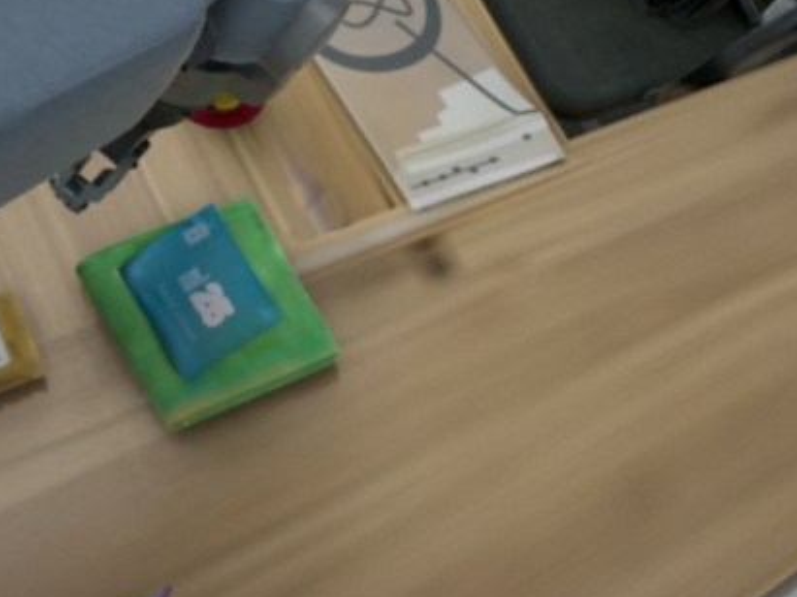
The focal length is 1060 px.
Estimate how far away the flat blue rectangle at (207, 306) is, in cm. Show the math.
Actual size: about 11.2 cm
Edge pixels: (163, 234), (234, 350)
Apparent size = sqrt((234 - 163)^2 + (350 - 234)^2) = 136 px
Depth = focal length * actual size / apparent size = 1060 * 11.2 / 136 = 87.3 cm
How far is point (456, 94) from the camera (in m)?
1.04
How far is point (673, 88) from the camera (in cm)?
149.8
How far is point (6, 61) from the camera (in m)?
0.39
